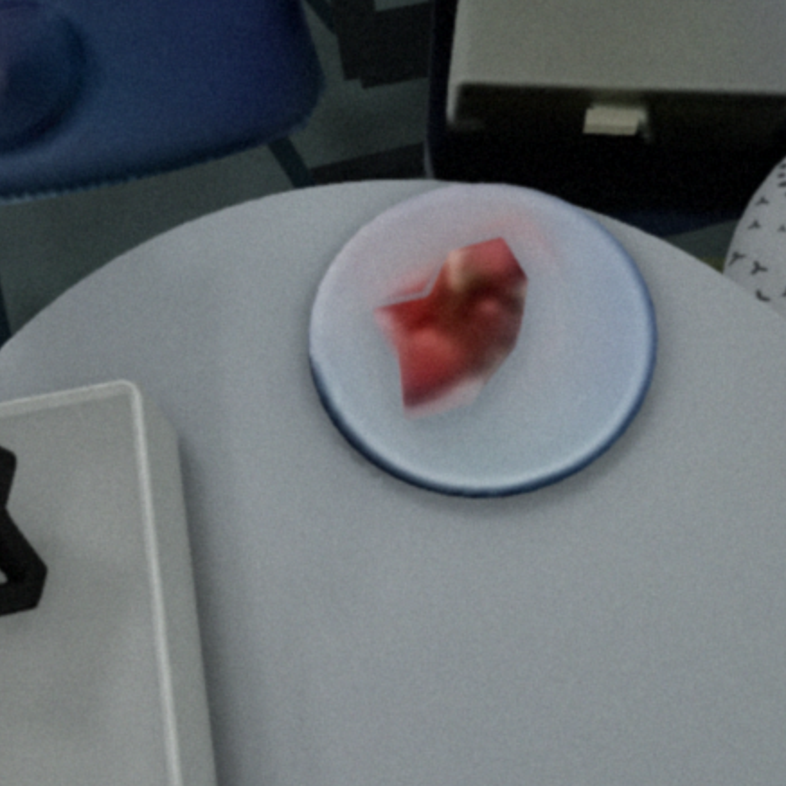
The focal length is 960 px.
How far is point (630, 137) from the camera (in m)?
0.73
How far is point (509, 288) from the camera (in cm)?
44.0
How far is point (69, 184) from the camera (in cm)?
85.1
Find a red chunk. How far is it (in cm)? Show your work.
Location: (470, 342)
Opposite edges: (389, 352), (524, 306)
Span in the image = sqrt((524 - 389)**2 + (352 - 306)**2) = 143 px
Real span ~ 6.5 cm
Depth = focal length * real span / span in the image = 960 * 6.5 / 143 = 43.6 cm
